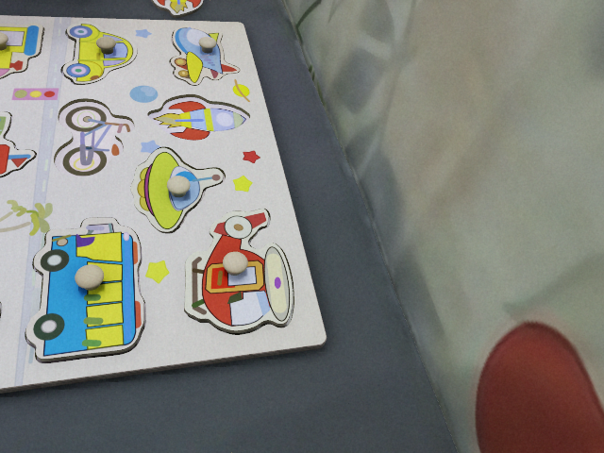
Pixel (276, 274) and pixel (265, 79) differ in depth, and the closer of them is pixel (276, 274).
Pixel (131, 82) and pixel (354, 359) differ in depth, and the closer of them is pixel (354, 359).
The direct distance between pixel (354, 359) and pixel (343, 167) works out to 14 centimeters.
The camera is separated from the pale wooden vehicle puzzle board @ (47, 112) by 32 centimeters.
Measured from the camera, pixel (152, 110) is 34 centimeters away.
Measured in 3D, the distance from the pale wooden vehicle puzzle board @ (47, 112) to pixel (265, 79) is 16 centimeters.
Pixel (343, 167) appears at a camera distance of 35 centimeters.
